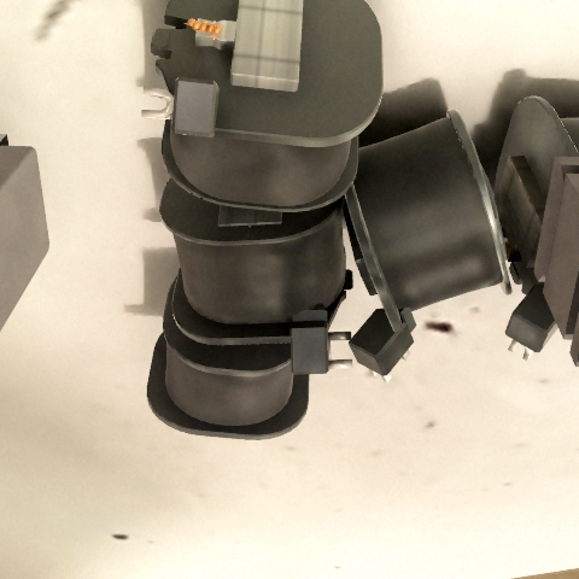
gripper-frame in-plane end effector move to the spot at x=264, y=542 = left: 1 cm and down: 18 cm
the spot at x=179, y=530 horizontal offset from tool tip = left: 4 cm
the spot at x=179, y=530 ahead of fingertips along the tool axis = 13 cm
left-right and up-down from the gripper axis to the spot at x=282, y=313 = left: 0 cm and down: 4 cm
forward distance from the gripper tips along the gripper's axis to the spot at x=282, y=313 = 5 cm
